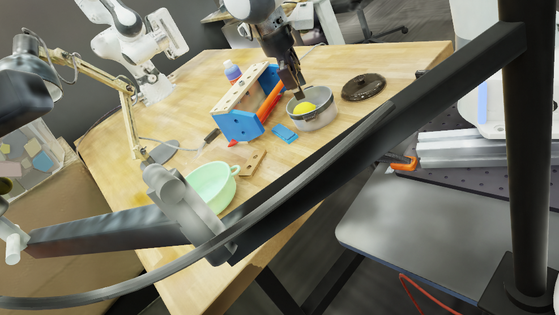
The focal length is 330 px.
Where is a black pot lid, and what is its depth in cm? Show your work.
Position in the image: (361, 83)
Opposite edges: (341, 98), (384, 77)
Apparent size = sqrt((384 - 341)^2 + (98 - 77)^2) = 48 px
Real size: about 12.2 cm
Depth = focal length * real size / apparent size = 330 * 12.2 / 48 = 83.9 cm
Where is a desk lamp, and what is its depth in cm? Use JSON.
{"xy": [21, 56], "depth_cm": 78.0}
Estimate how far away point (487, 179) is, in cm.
50.1
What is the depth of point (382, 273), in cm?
126.7
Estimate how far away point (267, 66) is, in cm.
101.3
